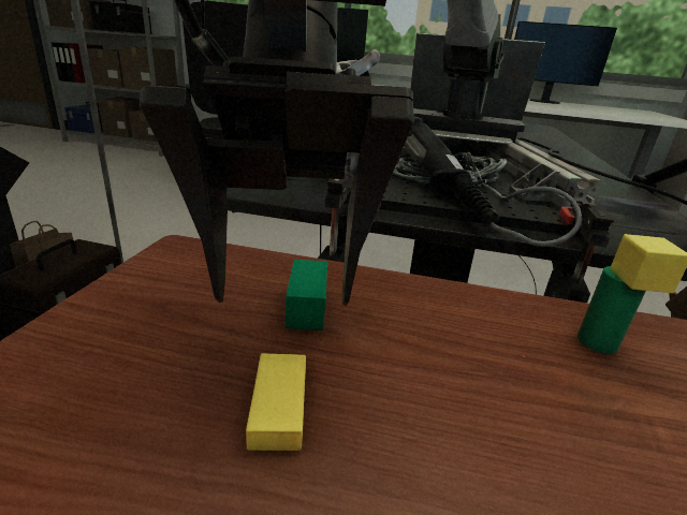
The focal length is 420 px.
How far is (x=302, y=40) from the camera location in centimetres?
22.0

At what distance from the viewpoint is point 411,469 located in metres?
0.21

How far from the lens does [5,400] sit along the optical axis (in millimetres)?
234

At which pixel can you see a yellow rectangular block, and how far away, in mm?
[286,382], 242 mm

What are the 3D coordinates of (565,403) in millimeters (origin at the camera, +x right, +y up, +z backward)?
(142, -94, -266)

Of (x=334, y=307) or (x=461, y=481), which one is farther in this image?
(x=334, y=307)

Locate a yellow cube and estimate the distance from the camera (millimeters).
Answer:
(630, 262), 284 millimeters

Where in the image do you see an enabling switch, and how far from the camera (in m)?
[420, 148], 0.570 m

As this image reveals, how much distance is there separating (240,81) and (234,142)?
0.147ft

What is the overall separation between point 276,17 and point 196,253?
0.26 metres

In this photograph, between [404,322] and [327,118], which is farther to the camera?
[404,322]

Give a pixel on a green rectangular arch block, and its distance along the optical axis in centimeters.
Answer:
(301, 311), 30.6 centimeters

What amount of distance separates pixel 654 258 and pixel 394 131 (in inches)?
7.87

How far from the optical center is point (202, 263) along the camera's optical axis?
0.40 m

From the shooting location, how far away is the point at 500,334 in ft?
1.08

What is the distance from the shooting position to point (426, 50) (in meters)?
1.08

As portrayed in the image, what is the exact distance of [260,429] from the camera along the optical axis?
0.21m

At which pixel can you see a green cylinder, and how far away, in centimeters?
[598,328], 31.1 centimeters

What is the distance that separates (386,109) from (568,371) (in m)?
0.23

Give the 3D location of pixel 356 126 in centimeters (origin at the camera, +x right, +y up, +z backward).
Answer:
(0.7, 6.8, -21.6)

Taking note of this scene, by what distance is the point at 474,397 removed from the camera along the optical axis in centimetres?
26.5
